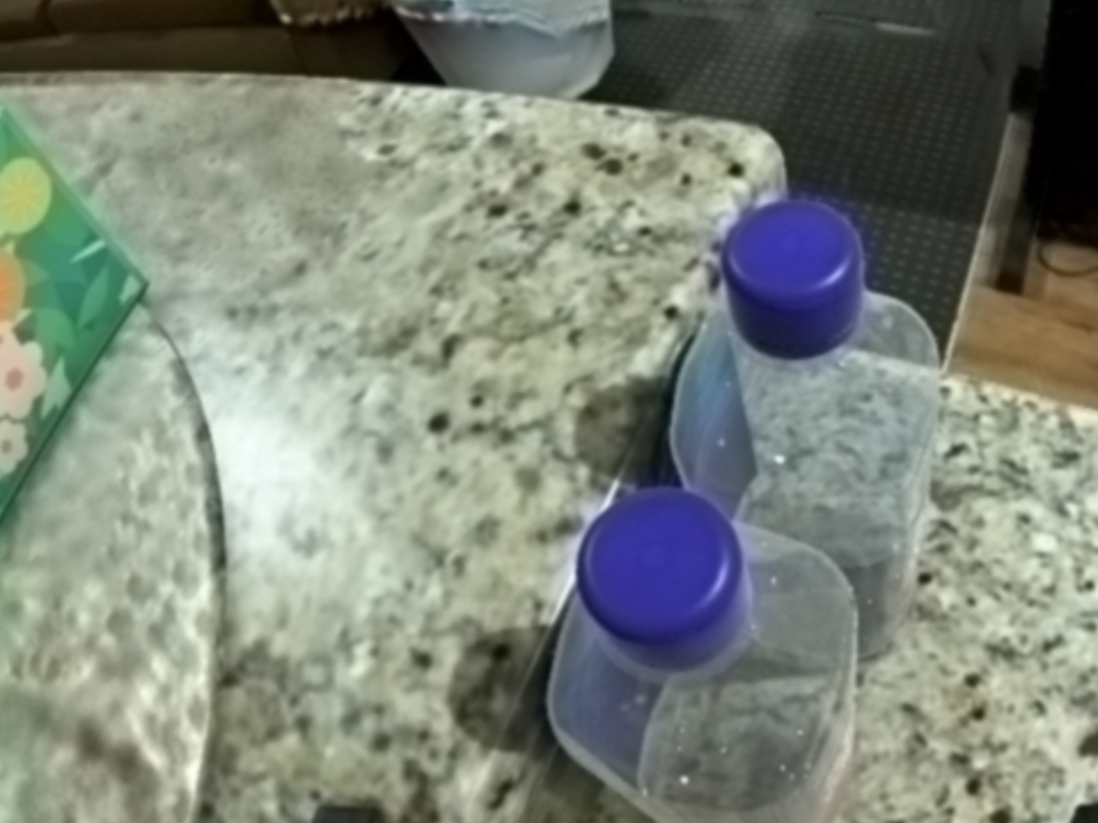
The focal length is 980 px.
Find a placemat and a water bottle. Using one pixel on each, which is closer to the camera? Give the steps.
Placemat: pixel (65, 656), depth: about 24.0 cm
Water bottle: pixel (789, 730), depth: about 19.0 cm
Comparison: 19.0 < 24.0
Closer: water bottle
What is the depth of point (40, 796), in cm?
21.9
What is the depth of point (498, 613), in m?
0.234
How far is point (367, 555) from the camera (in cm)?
24.8
